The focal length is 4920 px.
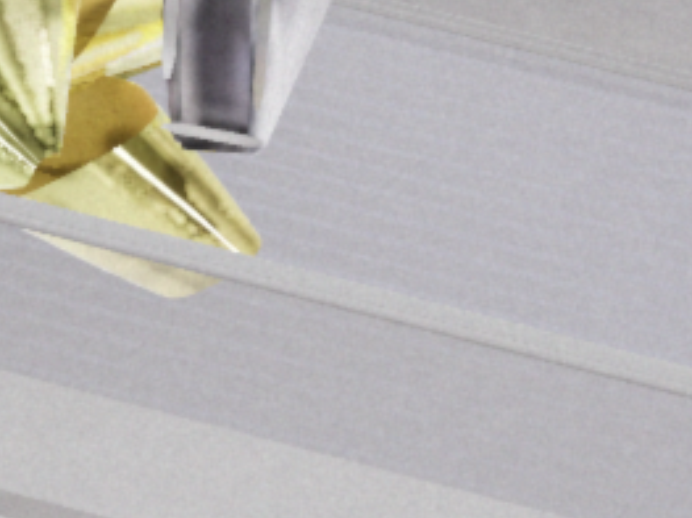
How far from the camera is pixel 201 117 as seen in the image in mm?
375

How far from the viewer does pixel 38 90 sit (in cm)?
38.9

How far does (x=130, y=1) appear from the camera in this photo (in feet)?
1.309

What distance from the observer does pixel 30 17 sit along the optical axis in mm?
392
